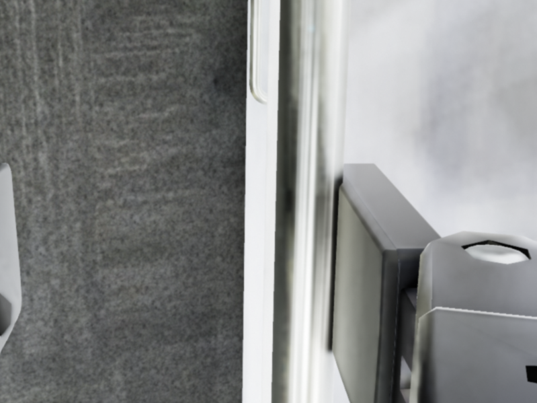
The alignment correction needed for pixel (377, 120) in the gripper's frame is 33 mm to the right and 12 mm up.
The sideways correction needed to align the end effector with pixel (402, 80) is 35 mm to the right.
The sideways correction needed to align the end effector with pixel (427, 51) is 37 mm to the right.
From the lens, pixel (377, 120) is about 132 mm away.
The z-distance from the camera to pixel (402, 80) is 124 mm.
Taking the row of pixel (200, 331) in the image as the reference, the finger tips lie above it.
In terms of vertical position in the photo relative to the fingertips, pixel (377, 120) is further up.
